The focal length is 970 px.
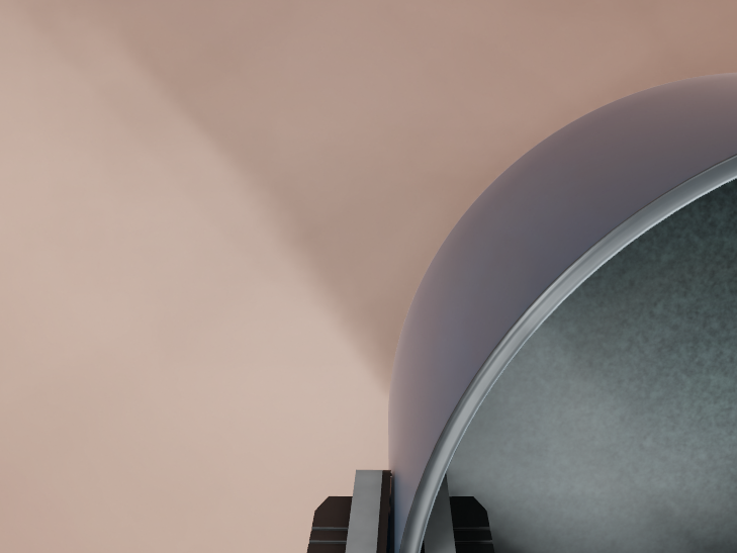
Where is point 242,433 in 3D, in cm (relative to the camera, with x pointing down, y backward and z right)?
(4.6, -28.8, -3.7)

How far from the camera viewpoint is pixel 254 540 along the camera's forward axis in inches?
11.81

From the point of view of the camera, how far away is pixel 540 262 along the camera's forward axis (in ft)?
0.49

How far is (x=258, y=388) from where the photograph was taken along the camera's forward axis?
28.4cm

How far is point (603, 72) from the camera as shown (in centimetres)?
25.9

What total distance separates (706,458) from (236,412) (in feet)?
0.43

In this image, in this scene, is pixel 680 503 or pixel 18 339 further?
pixel 18 339

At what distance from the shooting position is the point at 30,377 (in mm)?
281

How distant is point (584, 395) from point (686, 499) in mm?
42

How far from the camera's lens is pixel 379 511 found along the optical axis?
0.553ft

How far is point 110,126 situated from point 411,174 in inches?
3.21

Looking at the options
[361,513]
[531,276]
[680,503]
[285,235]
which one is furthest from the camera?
[285,235]

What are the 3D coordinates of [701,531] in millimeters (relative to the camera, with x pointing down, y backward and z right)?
(67, -251, 87)

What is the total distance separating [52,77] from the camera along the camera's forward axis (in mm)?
255

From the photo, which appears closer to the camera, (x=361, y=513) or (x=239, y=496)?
(x=361, y=513)

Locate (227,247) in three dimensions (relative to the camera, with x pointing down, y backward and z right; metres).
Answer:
(-0.008, -0.271, -0.039)

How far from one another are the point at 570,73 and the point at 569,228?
12.1cm

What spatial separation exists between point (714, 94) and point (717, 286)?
0.07 metres

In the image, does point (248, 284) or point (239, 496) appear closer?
point (248, 284)

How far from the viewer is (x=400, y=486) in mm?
165

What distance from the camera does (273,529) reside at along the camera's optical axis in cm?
29.9

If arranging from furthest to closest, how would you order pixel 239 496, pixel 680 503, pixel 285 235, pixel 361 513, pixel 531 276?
1. pixel 239 496
2. pixel 285 235
3. pixel 680 503
4. pixel 361 513
5. pixel 531 276

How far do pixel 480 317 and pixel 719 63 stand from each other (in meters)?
0.14
